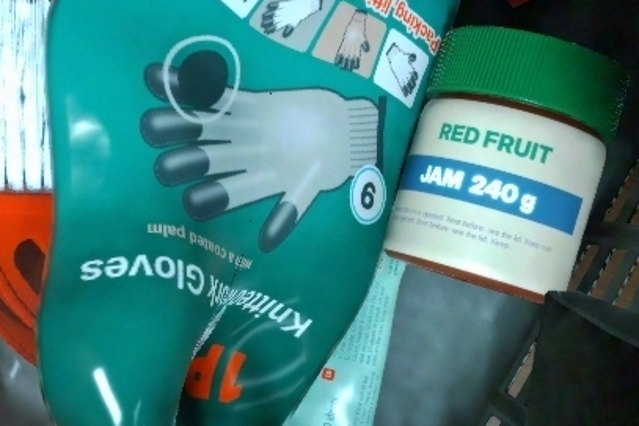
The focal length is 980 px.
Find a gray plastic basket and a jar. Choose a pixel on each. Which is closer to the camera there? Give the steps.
Gray plastic basket: pixel (611, 14), depth ≈ 38.7 cm
Jar: pixel (460, 189), depth ≈ 32.8 cm
Depths: 32.8 < 38.7
Closer to the camera: jar
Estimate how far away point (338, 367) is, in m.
0.365
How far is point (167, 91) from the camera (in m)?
0.288
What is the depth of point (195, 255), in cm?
28.5
